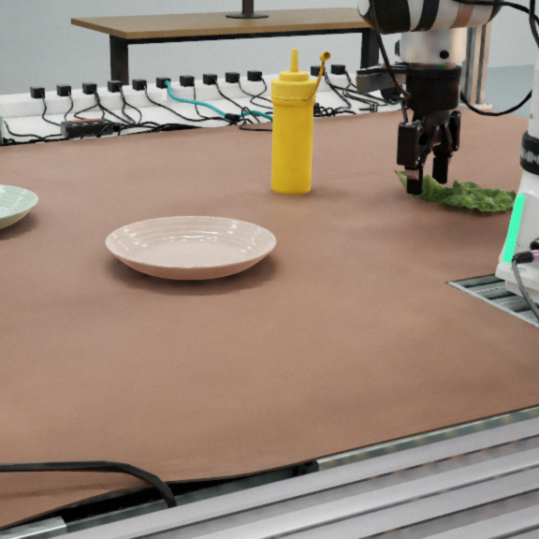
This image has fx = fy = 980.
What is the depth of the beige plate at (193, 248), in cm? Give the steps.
True span ≈ 19.1 cm
Edge pixels: (106, 247), (273, 247)
Span in pixels = 273 - 106 = 167 px
Depth = focal length * true span / span in pixels = 980 * 19.1 / 167 = 112.1 cm
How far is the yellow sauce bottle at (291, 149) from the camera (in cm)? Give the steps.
True span ≈ 13.8 cm
Edge pixels: (291, 194), (293, 100)
Span in pixels = sqrt((293 - 291)^2 + (194 - 100)^2) = 94 px
Depth = focal length * true span / span in pixels = 980 * 13.8 / 94 = 143.9 cm
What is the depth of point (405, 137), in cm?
134.5
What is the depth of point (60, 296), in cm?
104.6
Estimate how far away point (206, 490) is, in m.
0.735
